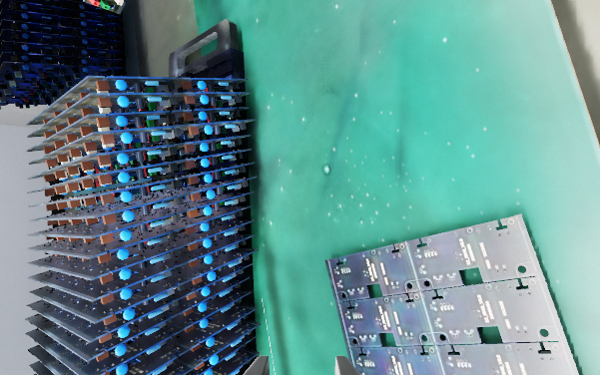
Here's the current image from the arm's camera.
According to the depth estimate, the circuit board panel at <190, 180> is 35.5 centimeters from the camera.
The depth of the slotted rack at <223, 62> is 44.4 centimeters.
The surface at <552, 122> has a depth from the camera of 23.6 centimeters.
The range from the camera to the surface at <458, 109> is 27.6 centimeters.
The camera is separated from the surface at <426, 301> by 28.0 centimeters.
